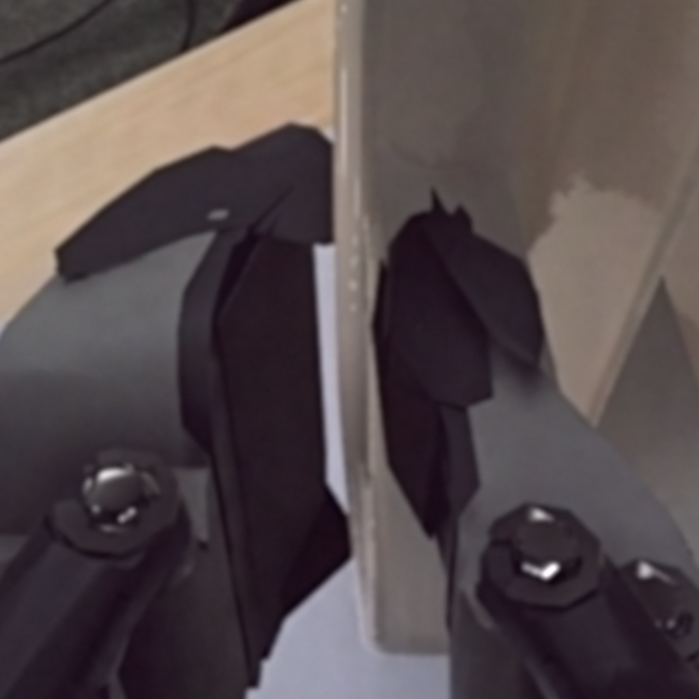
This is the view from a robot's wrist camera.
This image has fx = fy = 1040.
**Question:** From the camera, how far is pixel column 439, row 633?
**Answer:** 0.187 m

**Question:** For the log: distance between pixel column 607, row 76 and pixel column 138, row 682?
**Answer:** 0.095 m

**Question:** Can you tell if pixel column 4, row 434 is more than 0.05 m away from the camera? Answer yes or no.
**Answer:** yes

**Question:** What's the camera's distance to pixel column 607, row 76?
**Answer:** 0.137 m

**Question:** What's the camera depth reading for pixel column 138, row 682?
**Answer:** 0.086 m

